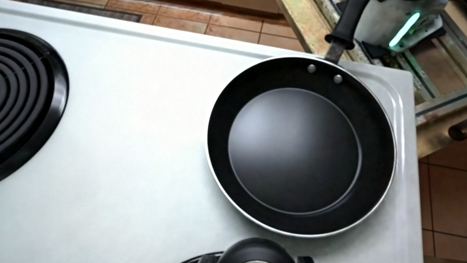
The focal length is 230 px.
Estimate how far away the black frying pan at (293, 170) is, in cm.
26.2
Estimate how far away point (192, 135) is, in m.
0.28
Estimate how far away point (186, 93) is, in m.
0.30
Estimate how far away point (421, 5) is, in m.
0.43
